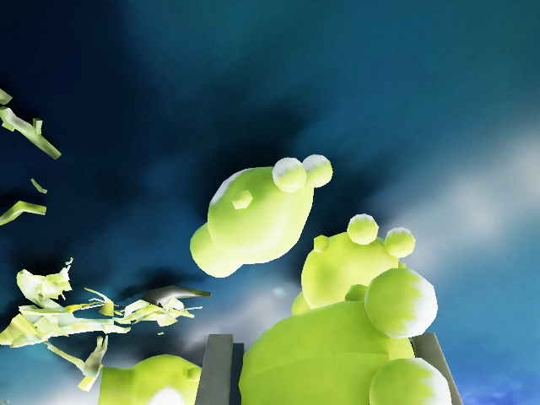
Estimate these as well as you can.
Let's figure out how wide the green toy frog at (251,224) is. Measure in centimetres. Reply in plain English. Probably around 3.1cm.
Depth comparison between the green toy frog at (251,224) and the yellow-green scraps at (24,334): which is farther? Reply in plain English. The more distant is the yellow-green scraps.
